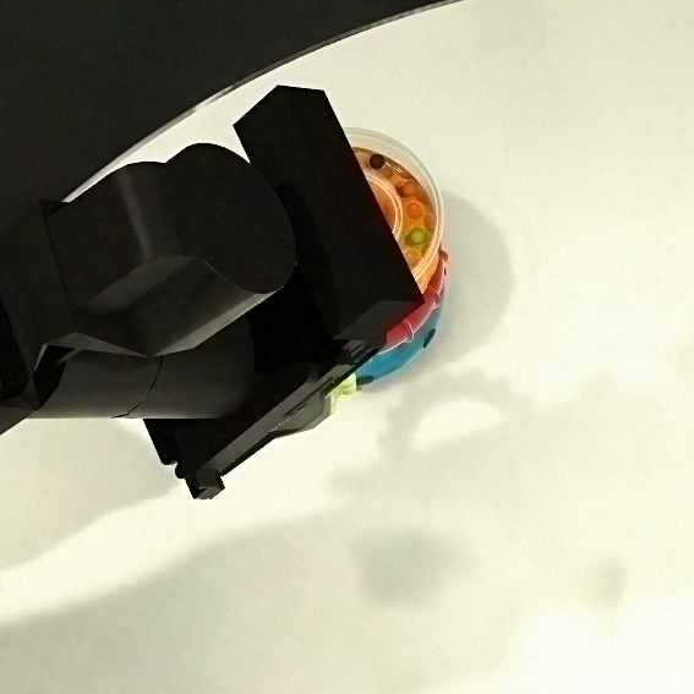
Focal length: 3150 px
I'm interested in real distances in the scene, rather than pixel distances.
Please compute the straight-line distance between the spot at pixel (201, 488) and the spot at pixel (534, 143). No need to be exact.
0.4 metres
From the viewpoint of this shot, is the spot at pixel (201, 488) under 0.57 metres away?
Nope
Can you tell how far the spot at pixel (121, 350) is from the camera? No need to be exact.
1.1 metres
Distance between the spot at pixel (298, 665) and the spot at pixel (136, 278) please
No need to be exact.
0.4 metres
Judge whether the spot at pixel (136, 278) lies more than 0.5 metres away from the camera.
Yep
